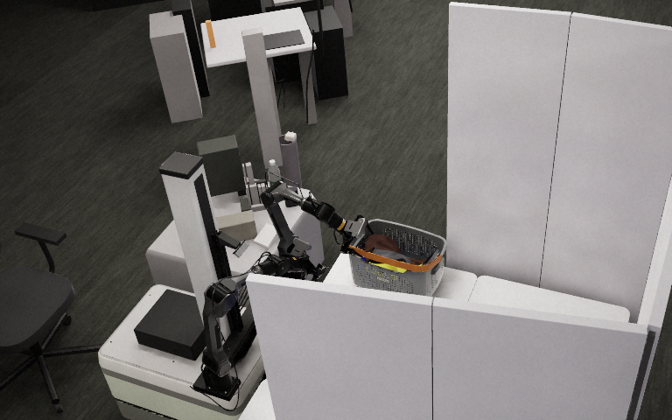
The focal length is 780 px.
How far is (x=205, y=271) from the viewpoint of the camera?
2888 millimetres

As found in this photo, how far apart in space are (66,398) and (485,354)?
9.380ft

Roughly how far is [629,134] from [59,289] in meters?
2.667

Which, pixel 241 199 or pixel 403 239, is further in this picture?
pixel 241 199

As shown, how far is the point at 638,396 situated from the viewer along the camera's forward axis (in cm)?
154.3

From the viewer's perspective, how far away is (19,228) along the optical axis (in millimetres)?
3789

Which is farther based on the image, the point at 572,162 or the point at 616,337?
the point at 572,162

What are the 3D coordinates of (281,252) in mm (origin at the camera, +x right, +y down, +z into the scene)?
(-221, 172, 3136)

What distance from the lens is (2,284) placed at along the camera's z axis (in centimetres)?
380.4

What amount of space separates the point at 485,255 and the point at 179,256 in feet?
4.910

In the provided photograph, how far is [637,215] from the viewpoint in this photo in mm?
2751

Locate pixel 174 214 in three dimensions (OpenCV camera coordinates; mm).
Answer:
(-573, 17, 2752)

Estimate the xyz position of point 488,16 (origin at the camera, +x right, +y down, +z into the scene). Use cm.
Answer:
(50.0, -63.5, 254.1)

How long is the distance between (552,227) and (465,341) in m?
1.531

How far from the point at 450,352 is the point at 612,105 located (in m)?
1.328

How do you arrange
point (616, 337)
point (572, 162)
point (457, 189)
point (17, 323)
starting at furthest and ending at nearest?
point (17, 323), point (457, 189), point (572, 162), point (616, 337)

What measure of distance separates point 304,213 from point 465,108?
1398mm

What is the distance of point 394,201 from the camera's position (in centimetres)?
482.4

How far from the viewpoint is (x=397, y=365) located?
1.667 m

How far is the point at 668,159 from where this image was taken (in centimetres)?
256.3

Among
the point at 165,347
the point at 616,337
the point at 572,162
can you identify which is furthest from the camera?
the point at 165,347

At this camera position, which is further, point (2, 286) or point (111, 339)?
point (2, 286)

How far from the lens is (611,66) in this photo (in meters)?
2.472
